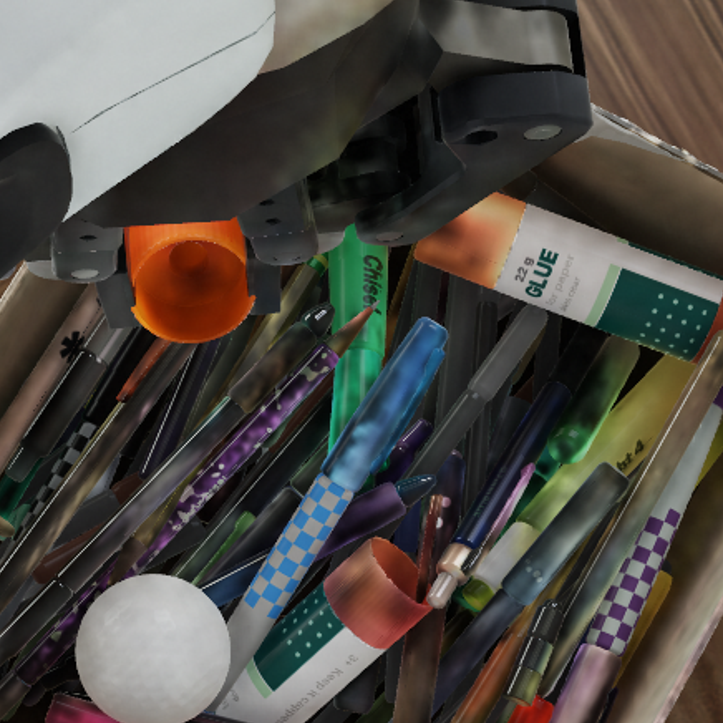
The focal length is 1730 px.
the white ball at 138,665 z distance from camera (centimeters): 45
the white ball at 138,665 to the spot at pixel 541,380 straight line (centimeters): 16
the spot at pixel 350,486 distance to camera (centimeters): 47
